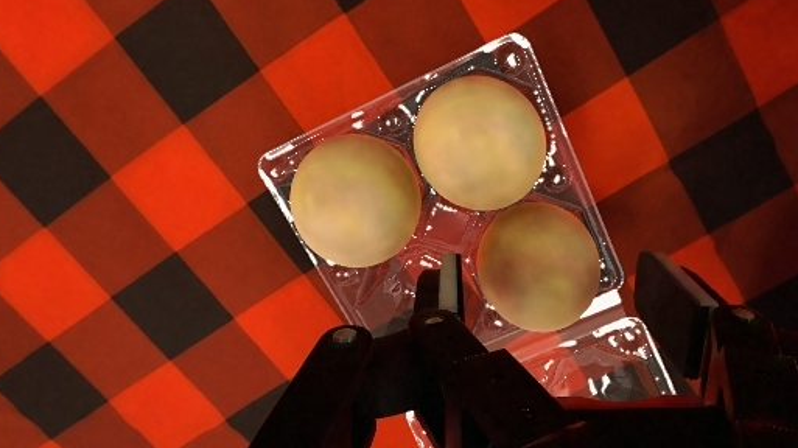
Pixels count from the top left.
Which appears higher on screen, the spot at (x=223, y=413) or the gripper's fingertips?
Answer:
The gripper's fingertips
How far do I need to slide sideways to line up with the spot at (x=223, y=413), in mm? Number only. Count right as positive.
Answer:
-143
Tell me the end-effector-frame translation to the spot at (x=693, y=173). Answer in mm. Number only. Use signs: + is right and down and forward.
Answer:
72, -20, 53
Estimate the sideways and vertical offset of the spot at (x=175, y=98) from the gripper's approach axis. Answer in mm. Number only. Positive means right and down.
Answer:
-142, -52
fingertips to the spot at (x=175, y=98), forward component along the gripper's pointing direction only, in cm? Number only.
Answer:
5.6
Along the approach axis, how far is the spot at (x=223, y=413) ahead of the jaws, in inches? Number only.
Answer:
2.2
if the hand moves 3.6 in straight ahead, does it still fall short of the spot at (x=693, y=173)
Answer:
No
